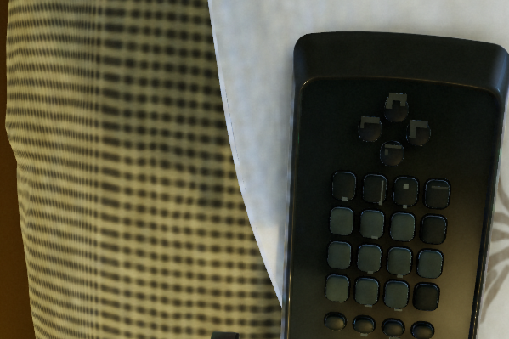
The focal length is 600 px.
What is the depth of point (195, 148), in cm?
21.3
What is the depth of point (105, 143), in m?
0.217
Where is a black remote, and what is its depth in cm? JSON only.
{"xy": [381, 289], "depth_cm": 15.4}
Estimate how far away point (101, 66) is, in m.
0.213
